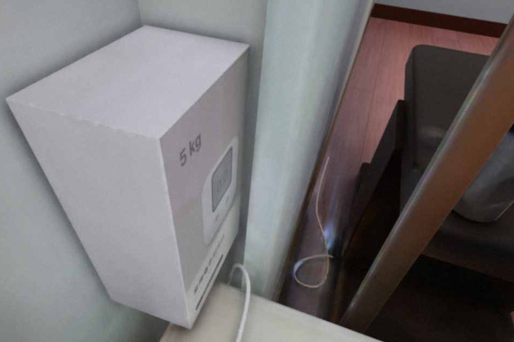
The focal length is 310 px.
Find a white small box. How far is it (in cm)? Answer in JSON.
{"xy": [147, 228], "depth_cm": 16.4}
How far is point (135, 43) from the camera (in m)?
0.180
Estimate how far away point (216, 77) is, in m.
0.156
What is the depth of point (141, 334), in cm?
35.6
